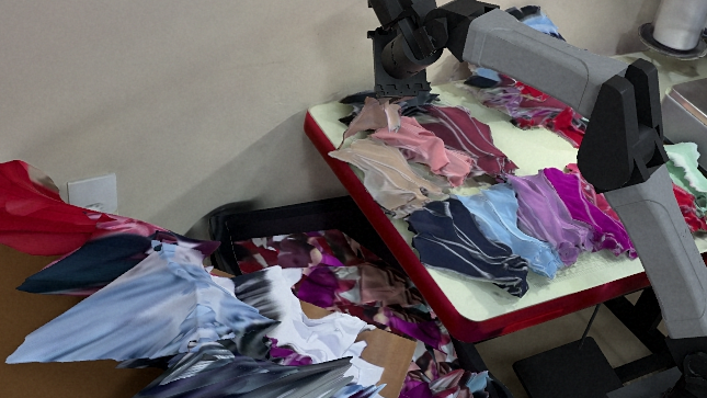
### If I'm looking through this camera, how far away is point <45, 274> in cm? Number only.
103

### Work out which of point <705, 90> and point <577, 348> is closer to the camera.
point <705, 90>

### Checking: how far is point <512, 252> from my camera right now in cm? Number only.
122

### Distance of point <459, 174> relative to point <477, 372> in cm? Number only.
32

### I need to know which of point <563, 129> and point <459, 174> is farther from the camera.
point <563, 129>

